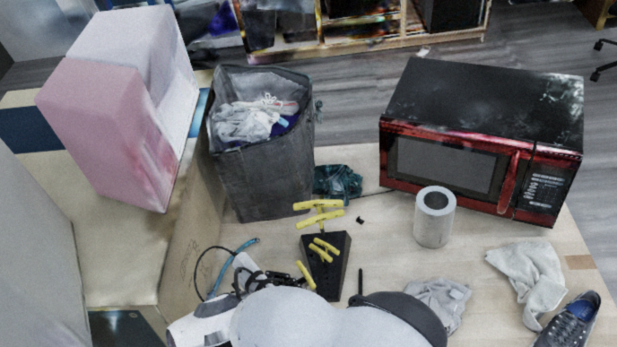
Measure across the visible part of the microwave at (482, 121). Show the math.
Real size ≈ 42.1 cm
Endpoints: (472, 210), (489, 65)
Size in pixels = sqrt((489 - 472)^2 + (210 - 65)^2) = 146 px
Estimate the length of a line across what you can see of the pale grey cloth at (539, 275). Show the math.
Real size ≈ 12.9 cm
Endpoints: (515, 290), (559, 264)
Size in pixels = sqrt((559 - 515)^2 + (290 - 264)^2) = 51 px
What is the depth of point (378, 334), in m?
0.47
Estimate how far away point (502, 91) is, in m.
1.21
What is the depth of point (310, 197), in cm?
138.2
